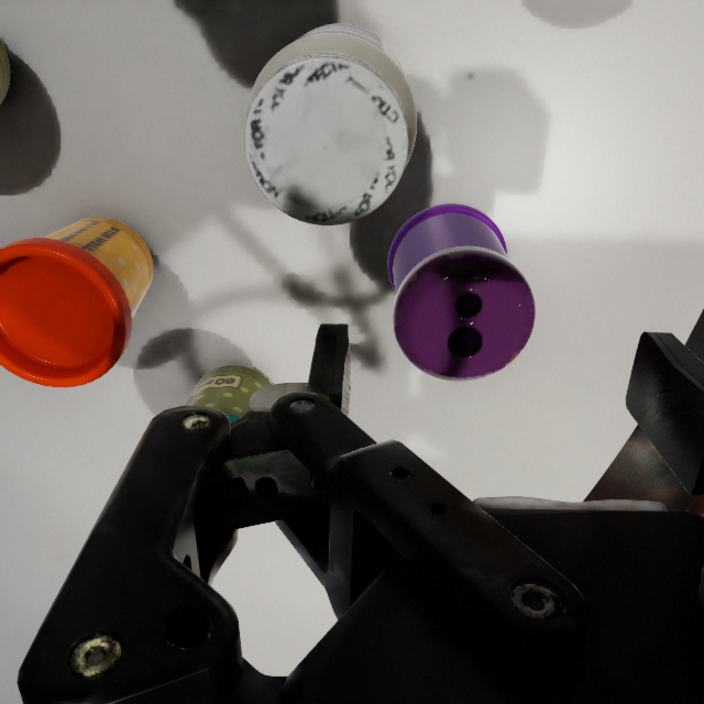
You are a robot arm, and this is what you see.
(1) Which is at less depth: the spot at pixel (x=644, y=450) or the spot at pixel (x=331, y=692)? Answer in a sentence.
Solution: I'd say the spot at pixel (x=331, y=692).
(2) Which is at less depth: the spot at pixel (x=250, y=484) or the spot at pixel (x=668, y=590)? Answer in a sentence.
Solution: I'd say the spot at pixel (x=668, y=590).
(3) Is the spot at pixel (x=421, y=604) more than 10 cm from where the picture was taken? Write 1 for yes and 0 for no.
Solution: 0
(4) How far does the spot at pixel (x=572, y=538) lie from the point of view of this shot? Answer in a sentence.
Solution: Its depth is about 9.4 cm.
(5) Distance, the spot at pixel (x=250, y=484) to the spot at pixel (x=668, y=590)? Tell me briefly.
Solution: About 6.8 cm, straight-line.
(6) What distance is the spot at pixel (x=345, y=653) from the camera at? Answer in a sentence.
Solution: The camera is 7.7 cm from the spot at pixel (x=345, y=653).
